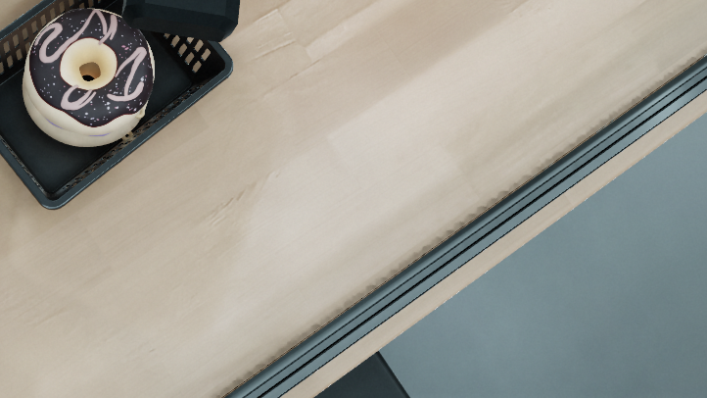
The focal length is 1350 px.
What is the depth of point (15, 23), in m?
0.85
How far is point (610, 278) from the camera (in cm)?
185.1
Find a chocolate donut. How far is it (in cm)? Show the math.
Position in the image: (58, 46)
Endpoints: (24, 72), (154, 72)
Span in the image = 154 − 24 = 130 px
Actual span ≈ 8.1 cm
Distance from the camera = focal length × actual span ÷ span in the image = 1350 × 8.1 ÷ 130 = 84.1 cm
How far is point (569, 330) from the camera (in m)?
1.82
